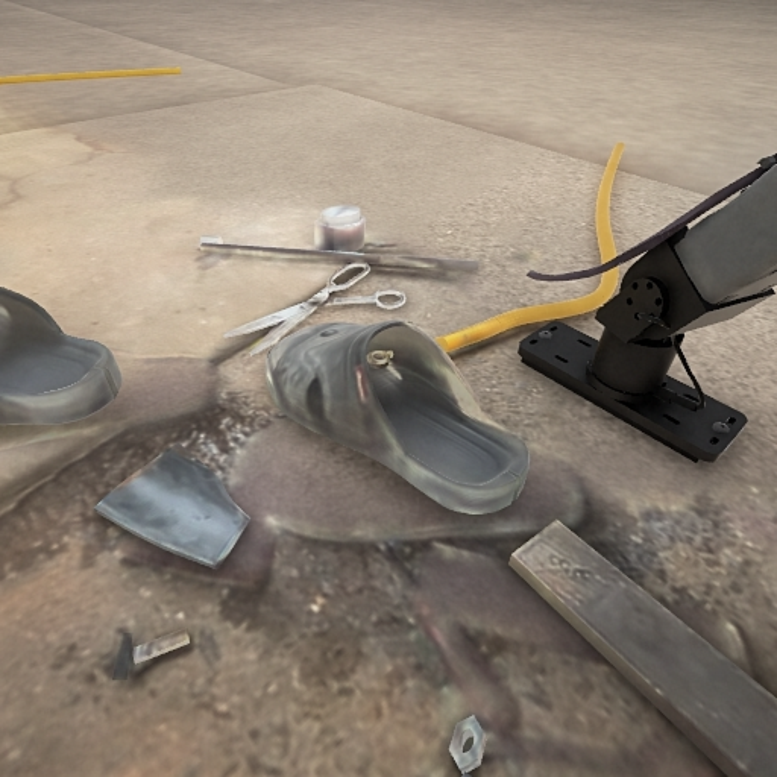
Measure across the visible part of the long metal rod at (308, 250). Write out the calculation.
Actual size ≈ 37.5 cm
Edges: (200, 243), (479, 263)
Apparent size = √((479 - 200)² + (263 - 243)²) = 280 px
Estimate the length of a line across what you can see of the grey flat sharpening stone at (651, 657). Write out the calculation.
Actual size ≈ 4.9 cm
Edges: (628, 681), (684, 623)
Apparent size = √((684 - 628)² + (681 - 623)²) = 81 px
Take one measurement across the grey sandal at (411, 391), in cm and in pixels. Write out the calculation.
Actual size ≈ 10.6 cm
Edges: (373, 459), (439, 344)
Apparent size = √((439 - 373)² + (459 - 344)²) = 133 px
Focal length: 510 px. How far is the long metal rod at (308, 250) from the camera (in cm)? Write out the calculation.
Depth = focal length · actual size / apparent size = 510 · 37.5 / 280 = 68.3 cm
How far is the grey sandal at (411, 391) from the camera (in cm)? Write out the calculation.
Depth = focal length · actual size / apparent size = 510 · 10.6 / 133 = 40.6 cm
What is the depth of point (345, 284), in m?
0.617
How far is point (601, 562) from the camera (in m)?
0.338
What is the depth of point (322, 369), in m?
0.402
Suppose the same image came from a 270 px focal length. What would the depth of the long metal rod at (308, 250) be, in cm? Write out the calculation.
Depth = focal length · actual size / apparent size = 270 · 37.5 / 280 = 36.2 cm
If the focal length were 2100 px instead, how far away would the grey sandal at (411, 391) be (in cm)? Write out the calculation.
Depth = focal length · actual size / apparent size = 2100 · 10.6 / 133 = 167.4 cm
